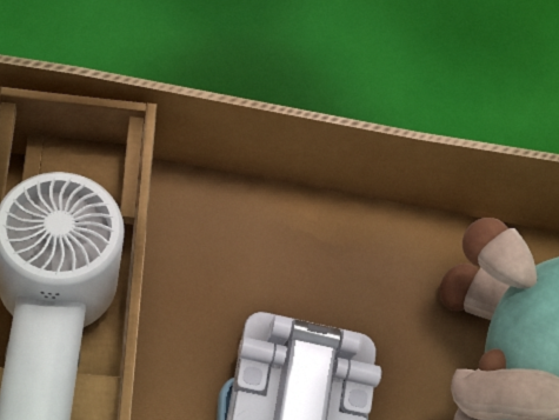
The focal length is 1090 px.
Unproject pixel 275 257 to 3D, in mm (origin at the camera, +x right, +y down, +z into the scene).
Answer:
(-2, 25, 569)

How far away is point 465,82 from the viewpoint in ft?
2.100

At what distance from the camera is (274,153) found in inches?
22.21

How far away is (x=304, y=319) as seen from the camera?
55.8 cm

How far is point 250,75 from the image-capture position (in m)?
0.615

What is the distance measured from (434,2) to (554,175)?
0.154 metres

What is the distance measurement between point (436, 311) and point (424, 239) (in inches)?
1.60

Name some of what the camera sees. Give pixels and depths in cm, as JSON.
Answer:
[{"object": "white handheld fan", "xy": [73, 240], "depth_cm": 45.9}]

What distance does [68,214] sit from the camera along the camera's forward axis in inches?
18.28

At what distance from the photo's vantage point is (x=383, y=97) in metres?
0.626

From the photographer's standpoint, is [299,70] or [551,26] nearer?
[299,70]

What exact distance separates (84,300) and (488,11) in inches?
12.90

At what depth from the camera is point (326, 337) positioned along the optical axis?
0.523 m

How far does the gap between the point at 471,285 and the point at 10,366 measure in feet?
0.779

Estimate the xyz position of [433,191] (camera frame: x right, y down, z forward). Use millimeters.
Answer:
(82, -10, 582)

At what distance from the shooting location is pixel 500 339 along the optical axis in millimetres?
503

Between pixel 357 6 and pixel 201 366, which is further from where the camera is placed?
pixel 357 6
